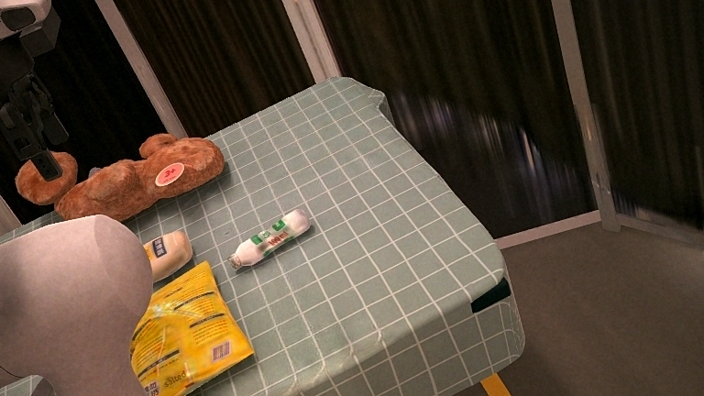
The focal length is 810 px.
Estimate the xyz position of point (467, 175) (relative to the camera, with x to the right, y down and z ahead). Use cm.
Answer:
(28.6, -5.5, 199.5)

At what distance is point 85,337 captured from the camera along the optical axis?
0.645 meters

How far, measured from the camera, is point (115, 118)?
6.517ft

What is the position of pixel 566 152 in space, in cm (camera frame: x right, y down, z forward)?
(52.4, -11.1, 197.1)

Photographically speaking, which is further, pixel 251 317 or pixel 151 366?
pixel 251 317

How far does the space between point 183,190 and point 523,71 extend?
0.861 m

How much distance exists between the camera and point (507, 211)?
206.3cm

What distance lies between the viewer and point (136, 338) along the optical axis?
3.617 feet

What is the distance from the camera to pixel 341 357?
1.001 metres

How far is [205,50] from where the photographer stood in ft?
6.313

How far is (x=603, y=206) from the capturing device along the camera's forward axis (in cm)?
204.5

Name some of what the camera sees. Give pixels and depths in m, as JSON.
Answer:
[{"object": "brown plush toy", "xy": [124, 184], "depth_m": 1.336}]

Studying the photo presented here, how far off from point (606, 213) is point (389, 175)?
3.203 ft

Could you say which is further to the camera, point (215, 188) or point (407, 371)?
point (215, 188)

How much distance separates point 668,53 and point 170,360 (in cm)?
117.3

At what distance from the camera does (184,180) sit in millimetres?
1365

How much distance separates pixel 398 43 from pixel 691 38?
0.598 meters
